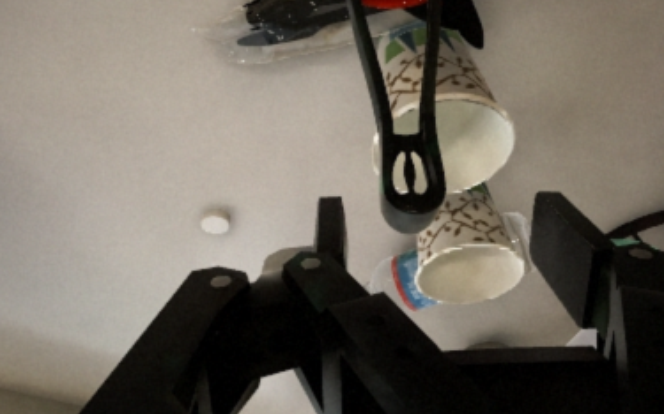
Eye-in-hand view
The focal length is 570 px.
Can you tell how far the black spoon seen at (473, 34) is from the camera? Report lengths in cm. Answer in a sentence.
Relative to the camera, the black spoon seen at (473, 34) sits at a depth of 24.8 centimeters.
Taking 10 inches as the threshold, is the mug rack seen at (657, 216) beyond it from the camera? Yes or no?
Yes.
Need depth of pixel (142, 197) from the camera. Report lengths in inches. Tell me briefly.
The range from the camera to pixel (142, 197) is 21.5 inches.
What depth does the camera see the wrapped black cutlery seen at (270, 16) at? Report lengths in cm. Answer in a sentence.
In camera coordinates, the wrapped black cutlery seen at (270, 16) has a depth of 37.9 centimeters.
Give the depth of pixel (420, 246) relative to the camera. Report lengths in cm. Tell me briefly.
Pixel (420, 246) appears at a camera distance of 47.0 centimeters.
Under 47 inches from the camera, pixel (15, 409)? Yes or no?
Yes.
